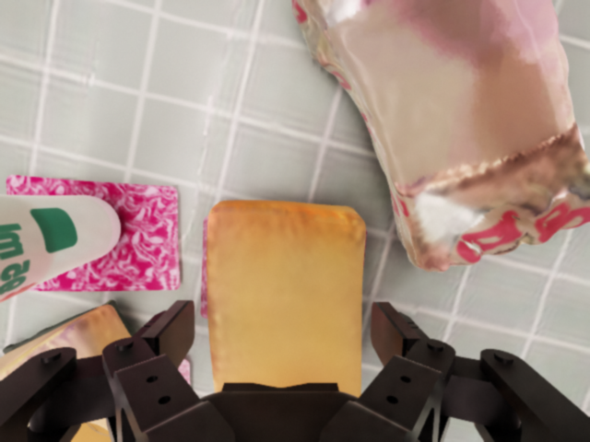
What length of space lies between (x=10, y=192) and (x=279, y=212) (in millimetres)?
140

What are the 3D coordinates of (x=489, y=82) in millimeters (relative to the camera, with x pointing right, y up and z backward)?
(78, 55, -114)

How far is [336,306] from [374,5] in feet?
0.395

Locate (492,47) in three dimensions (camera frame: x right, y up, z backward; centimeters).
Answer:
(7.8, 6.9, -11.4)

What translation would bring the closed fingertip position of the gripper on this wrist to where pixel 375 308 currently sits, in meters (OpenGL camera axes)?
(0.043, 0.006, 0.011)

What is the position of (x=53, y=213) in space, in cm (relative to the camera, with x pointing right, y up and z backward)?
(-9.1, 0.3, -10.8)

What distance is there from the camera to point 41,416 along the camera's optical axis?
0.266ft

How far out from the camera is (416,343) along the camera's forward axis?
0.316 ft

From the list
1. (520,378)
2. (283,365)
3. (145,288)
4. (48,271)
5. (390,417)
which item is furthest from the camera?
(145,288)

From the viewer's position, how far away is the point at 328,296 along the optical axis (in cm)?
12.7

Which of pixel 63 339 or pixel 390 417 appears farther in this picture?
pixel 63 339

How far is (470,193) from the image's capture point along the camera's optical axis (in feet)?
0.387

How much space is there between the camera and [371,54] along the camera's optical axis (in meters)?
0.111

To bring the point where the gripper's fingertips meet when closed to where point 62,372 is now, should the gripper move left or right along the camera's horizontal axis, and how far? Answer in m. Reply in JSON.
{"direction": "left", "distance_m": 0.060}

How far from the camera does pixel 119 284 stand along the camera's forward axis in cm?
15.3

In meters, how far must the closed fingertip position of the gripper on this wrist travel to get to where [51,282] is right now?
0.125

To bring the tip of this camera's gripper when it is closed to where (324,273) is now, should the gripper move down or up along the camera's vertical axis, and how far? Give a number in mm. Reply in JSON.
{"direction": "up", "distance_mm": 24}

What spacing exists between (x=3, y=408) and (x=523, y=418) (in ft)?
0.404

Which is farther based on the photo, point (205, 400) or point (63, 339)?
point (63, 339)

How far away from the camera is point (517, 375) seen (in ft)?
0.265

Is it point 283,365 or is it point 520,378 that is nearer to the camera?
point 520,378

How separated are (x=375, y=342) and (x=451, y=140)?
0.094 meters

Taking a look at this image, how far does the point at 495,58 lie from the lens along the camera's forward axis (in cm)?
11.4

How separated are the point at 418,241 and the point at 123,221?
0.144 meters

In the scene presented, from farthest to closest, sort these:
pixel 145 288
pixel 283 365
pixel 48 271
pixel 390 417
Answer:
pixel 145 288
pixel 283 365
pixel 48 271
pixel 390 417

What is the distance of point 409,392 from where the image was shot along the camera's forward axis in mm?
66

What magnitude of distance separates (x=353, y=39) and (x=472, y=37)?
4.8cm
